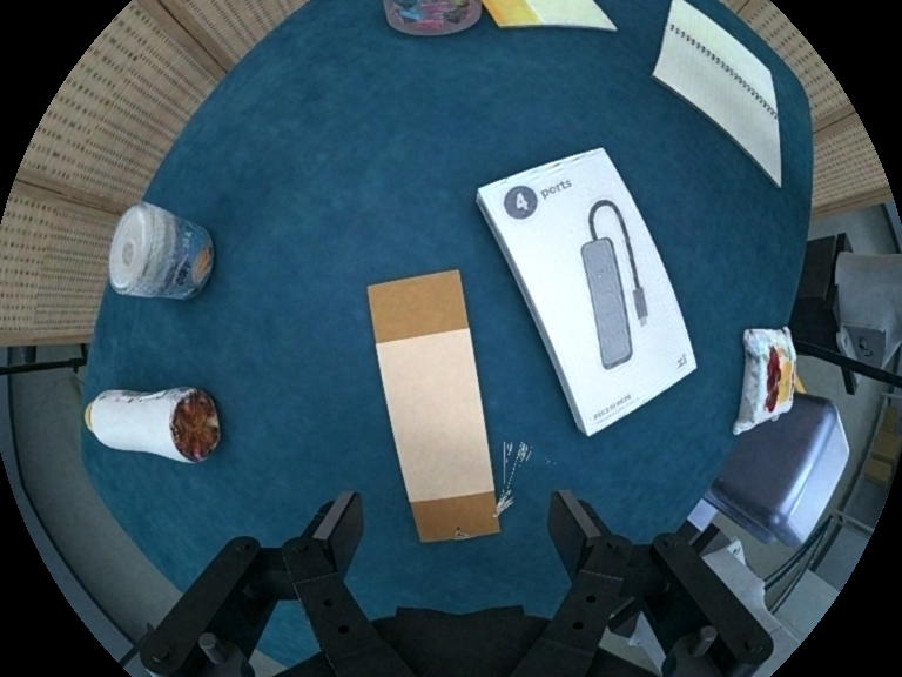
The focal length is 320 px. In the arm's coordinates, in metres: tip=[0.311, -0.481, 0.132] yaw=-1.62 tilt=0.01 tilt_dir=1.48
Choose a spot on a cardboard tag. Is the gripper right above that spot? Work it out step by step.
Cardboard tag: pixel (439, 428)
Spot straight below the gripper: (455, 432)
Offset right in the image ≈ -0.012 m
Offset up in the image ≈ 0.003 m
Image right, in the arm's axes = (cos(yaw), sin(yaw)) = (cos(-1.62), sin(-1.62)) = (-0.049, -0.999)
Image up, in the arm's axes = (-sin(yaw), cos(yaw)) = (0.999, -0.049)
Move = offset right × image right + offset up × image up = -0.012 × (-0.049, -0.999) + 0.003 × (0.999, -0.049) = (0.004, 0.012) m
Target = tip + move = (0.311, -0.481) + (0.004, 0.012) = (0.315, -0.469) m
Distance to move = √(0.004² + 0.012²) = 0.013 m
Lined up (within 0.02 m)? 0.013 < 0.02, so yes
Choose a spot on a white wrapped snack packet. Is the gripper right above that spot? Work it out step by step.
White wrapped snack packet: pixel (769, 401)
Spot straight below the gripper: (455, 432)
Offset right in the image ≈ 0.311 m
Offset up in the image ≈ 0.007 m
Image right, in the arm's axes = (cos(yaw), sin(yaw)) = (cos(-1.62), sin(-1.62)) = (-0.049, -0.999)
Image up, in the arm's axes = (-sin(yaw), cos(yaw)) = (0.999, -0.049)
Move = offset right × image right + offset up × image up = 0.311 × (-0.049, -0.999) + 0.007 × (0.999, -0.049) = (-0.008, -0.311) m
Target = tip + move = (0.311, -0.481) + (-0.008, -0.311) = (0.303, -0.792) m
Distance to move = √((-0.008)² + (-0.311)²) = 0.311 m
Lined up (within 0.02 m)? 0.311 ≥ 0.02, so no
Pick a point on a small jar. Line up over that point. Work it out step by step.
Small jar: pixel (192, 236)
Spot straight below the gripper: (455, 432)
Offset right in the image ≈ -0.215 m
Offset up in the image ≈ 0.154 m
Image right, in the arm's axes = (cos(yaw), sin(yaw)) = (cos(-1.62), sin(-1.62)) = (-0.049, -0.999)
Image up, in the arm's axes = (-sin(yaw), cos(yaw)) = (0.999, -0.049)
Move = offset right × image right + offset up × image up = -0.215 × (-0.049, -0.999) + 0.154 × (0.999, -0.049) = (0.164, 0.207) m
Target = tip + move = (0.311, -0.481) + (0.164, 0.207) = (0.475, -0.274) m
Distance to move = √(0.164² + 0.207²) = 0.264 m
Lined up before moving (within 0.02 m)? 0.264 ≥ 0.02, so no
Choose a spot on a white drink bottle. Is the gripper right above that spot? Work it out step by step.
White drink bottle: pixel (180, 426)
Spot straight below the gripper: (455, 432)
Offset right in the image ≈ -0.212 m
Offset up in the image ≈ 0.005 m
Image right, in the arm's axes = (cos(yaw), sin(yaw)) = (cos(-1.62), sin(-1.62)) = (-0.049, -0.999)
Image up, in the arm's axes = (-sin(yaw), cos(yaw)) = (0.999, -0.049)
Move = offset right × image right + offset up × image up = -0.212 × (-0.049, -0.999) + 0.005 × (0.999, -0.049) = (0.015, 0.212) m
Target = tip + move = (0.311, -0.481) + (0.015, 0.212) = (0.326, -0.269) m
Distance to move = √(0.015² + 0.212²) = 0.213 m
Lined up (within 0.02 m)? 0.213 ≥ 0.02, so no
